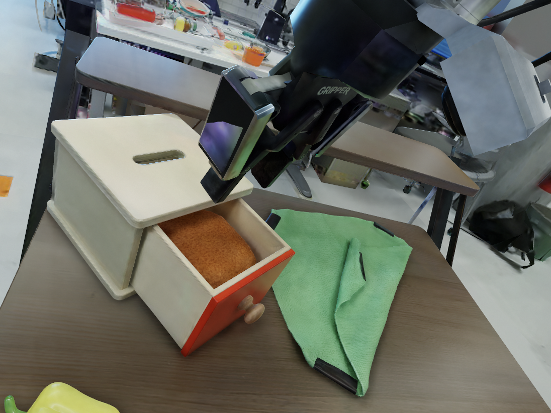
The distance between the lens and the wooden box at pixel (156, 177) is 14 inches.
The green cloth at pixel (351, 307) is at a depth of 19 inches.
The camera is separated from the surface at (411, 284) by 23 inches.
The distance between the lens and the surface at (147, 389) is 12 inches.
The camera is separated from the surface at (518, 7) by 10 inches.
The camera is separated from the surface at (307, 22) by 8 inches.
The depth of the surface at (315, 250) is 21 inches.
